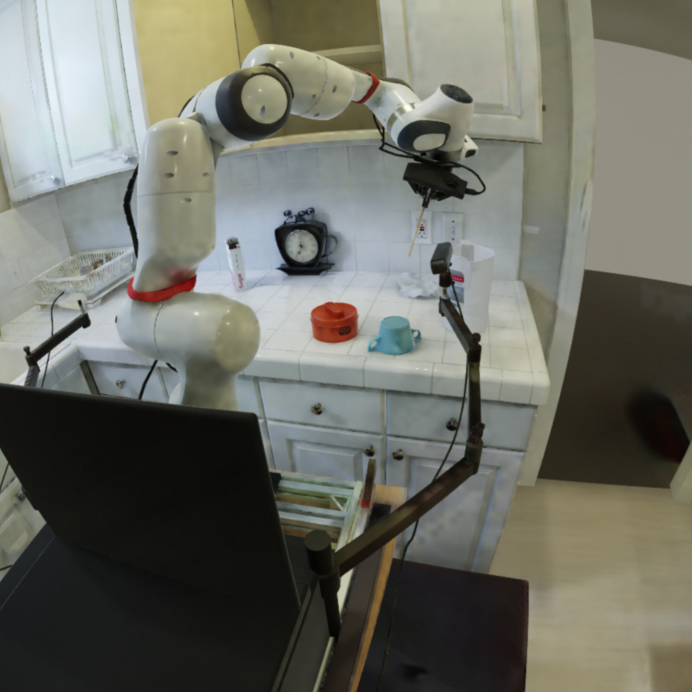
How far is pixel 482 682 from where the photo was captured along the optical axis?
81.7 cm

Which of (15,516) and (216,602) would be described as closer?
(216,602)

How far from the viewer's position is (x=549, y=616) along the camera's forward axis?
1.247 meters

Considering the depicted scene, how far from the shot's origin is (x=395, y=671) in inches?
34.17

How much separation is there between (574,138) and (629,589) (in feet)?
5.198

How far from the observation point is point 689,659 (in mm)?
954

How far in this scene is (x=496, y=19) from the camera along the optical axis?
0.822 meters

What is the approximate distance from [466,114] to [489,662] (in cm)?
123.2

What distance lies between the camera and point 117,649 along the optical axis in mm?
317

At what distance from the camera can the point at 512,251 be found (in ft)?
4.556

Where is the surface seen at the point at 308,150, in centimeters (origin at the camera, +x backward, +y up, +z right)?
(-140.0, 65.9, -11.5)

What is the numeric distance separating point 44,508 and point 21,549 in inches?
36.99

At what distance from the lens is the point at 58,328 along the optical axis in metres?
1.373

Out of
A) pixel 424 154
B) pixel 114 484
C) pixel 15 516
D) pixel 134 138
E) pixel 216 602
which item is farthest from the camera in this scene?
pixel 134 138

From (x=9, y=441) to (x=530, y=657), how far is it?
5.051 ft

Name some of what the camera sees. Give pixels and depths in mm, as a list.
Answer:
- cabinet door [66,35]: 1037 mm
- black cup-shaped clock [307,237]: 1503 mm

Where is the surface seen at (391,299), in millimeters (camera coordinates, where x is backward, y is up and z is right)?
(-1327, 139, 136)

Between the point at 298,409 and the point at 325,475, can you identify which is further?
the point at 325,475
